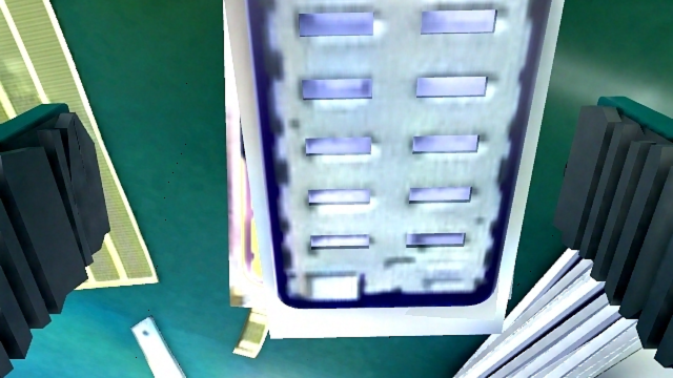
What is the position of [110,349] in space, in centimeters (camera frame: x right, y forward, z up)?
(-17.2, 34.8, -12.2)

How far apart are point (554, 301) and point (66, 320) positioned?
13.26 inches

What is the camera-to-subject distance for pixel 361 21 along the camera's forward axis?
0.117 m

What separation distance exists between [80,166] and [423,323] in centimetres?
13.3

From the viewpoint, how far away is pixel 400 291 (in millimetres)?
158

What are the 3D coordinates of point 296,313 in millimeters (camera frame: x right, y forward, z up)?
(-15, 167, -46)

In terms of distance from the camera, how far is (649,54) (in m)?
0.226

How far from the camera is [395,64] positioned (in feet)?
0.395

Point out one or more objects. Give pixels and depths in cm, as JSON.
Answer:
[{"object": "small white strip", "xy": [161, 356], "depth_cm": 34.5}]

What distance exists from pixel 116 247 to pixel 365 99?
243mm

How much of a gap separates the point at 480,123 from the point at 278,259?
76mm

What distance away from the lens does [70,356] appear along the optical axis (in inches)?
13.97

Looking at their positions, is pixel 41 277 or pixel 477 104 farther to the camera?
pixel 477 104

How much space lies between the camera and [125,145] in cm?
27.0

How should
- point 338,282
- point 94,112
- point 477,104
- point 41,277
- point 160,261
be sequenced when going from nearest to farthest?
1. point 41,277
2. point 477,104
3. point 338,282
4. point 94,112
5. point 160,261

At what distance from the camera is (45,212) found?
0.063 m

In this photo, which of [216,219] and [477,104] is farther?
[216,219]

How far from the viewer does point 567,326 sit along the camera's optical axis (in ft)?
0.839
